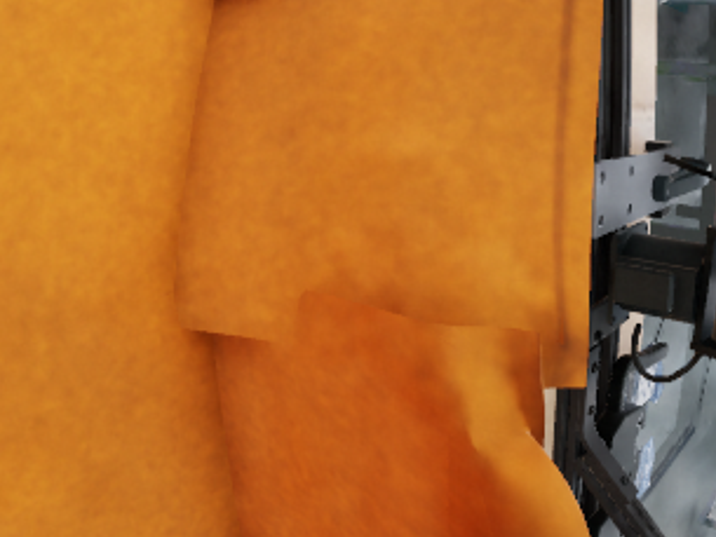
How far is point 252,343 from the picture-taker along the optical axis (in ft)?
0.434

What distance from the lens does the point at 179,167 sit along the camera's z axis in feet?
0.431

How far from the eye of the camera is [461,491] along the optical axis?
0.288 feet

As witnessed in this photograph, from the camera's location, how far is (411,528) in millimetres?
102

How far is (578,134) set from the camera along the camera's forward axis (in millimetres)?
106

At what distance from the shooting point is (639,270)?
16.12 inches

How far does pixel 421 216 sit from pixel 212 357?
0.058 meters

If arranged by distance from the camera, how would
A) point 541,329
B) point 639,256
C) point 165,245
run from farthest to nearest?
1. point 639,256
2. point 165,245
3. point 541,329

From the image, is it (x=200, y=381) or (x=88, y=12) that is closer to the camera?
(x=88, y=12)

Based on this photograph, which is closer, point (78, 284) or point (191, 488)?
point (78, 284)

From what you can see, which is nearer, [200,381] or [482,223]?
[482,223]

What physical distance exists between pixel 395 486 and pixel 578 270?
46 millimetres

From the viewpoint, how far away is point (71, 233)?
0.116m

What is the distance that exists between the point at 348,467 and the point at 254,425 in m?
0.029

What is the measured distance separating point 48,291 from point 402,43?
0.077m

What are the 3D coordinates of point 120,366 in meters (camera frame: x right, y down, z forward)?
(-0.047, 0.018, 0.126)

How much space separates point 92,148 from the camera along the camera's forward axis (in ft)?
0.384

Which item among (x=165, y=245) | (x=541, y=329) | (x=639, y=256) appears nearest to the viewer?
(x=541, y=329)

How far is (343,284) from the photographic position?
0.117 meters

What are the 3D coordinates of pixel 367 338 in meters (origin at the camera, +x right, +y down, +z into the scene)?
(0.001, 0.011, 0.106)

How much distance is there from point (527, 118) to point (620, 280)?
345 mm

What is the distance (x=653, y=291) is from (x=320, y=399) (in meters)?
0.348

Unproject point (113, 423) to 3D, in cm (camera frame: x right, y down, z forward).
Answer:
(-4.9, 2.9, 12.6)
